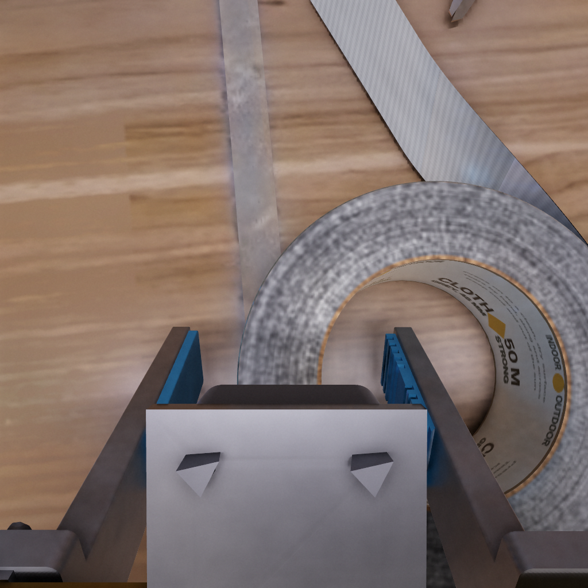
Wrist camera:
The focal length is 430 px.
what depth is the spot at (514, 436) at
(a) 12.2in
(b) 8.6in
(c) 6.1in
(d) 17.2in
(c)
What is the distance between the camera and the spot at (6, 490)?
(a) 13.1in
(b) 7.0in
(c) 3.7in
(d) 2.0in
(b)
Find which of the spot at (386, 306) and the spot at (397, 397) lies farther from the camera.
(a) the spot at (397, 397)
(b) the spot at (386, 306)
(b)
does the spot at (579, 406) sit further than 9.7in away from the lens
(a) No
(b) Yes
(a)
